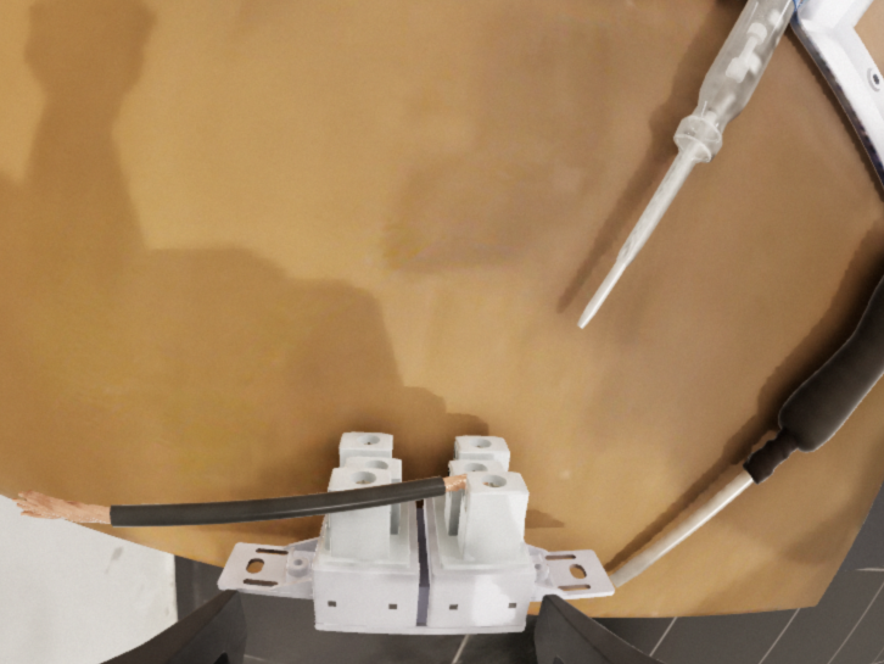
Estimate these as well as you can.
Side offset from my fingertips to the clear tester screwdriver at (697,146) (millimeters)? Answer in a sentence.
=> The lateral move that lines the hand up with the clear tester screwdriver at (697,146) is 73 millimetres to the right.
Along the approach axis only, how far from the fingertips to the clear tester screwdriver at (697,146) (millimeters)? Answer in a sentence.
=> The remaining forward travel before the fingers are even with the clear tester screwdriver at (697,146) is 24 millimetres.
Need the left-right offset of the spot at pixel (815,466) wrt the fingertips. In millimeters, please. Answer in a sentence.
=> Lining my fingers up with the spot at pixel (815,466) takes a sideways move of 151 millimetres to the right.
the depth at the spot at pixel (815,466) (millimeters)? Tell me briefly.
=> The spot at pixel (815,466) sits 136 millimetres from the camera.
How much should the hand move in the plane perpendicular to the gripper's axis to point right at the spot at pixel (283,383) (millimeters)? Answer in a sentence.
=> The in-plane displacement between the gripper axis and the spot at pixel (283,383) amounts to 26 millimetres to the left and 45 millimetres up.
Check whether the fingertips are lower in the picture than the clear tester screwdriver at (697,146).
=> Yes.
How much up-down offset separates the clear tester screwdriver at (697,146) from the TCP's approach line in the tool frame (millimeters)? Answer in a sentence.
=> In the end effector frame, the vertical misalignment between the approach axis and the clear tester screwdriver at (697,146) is 106 millimetres up.
